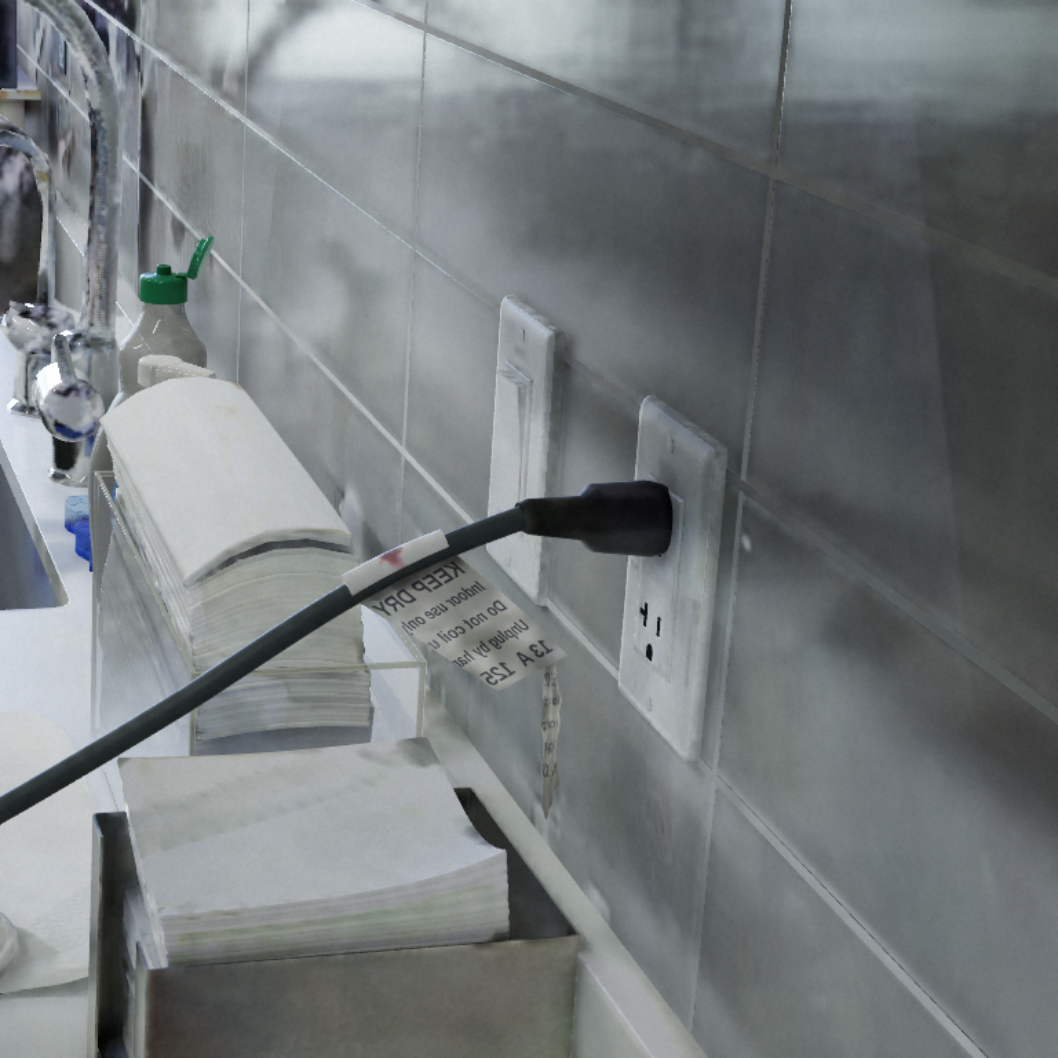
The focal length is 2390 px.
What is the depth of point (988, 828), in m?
0.636
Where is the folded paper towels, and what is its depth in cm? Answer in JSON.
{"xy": [185, 459], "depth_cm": 115.7}
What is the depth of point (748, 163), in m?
0.768
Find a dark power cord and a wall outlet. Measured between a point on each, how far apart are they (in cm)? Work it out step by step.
Dark power cord: pixel (148, 726), depth ≈ 79.1 cm
Wall outlet: pixel (670, 631), depth ≈ 82.9 cm
Offset across the image ≈ 17.8 cm
Depth offset = 82.9 - 79.1 = 3.8 cm
Total distance = √(offset across the image² + depth offset²) = √(17.8² + 3.8²) = 18.2 cm
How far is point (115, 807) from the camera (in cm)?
123.6
